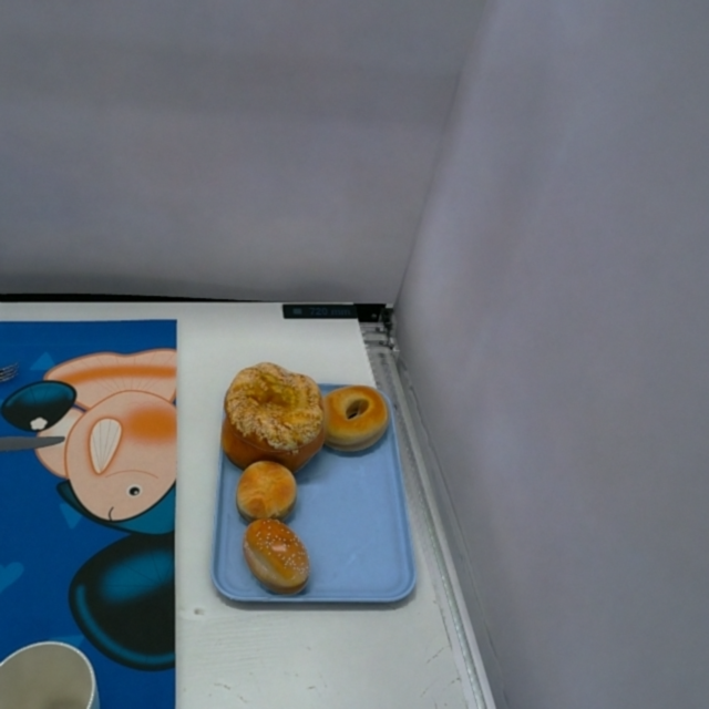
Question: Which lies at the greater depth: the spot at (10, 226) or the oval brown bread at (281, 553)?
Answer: The more distant is the spot at (10, 226).

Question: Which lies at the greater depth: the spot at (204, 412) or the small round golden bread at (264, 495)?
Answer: The more distant is the spot at (204, 412).

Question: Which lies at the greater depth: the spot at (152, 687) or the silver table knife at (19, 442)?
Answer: The more distant is the silver table knife at (19, 442).

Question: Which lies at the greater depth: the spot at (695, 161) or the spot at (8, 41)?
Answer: The more distant is the spot at (8, 41).

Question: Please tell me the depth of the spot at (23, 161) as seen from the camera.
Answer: Depth: 84.7 cm.

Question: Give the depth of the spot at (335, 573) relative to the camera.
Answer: I'd estimate 75.0 cm.

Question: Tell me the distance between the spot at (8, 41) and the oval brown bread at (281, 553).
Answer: I get 62.1 cm.

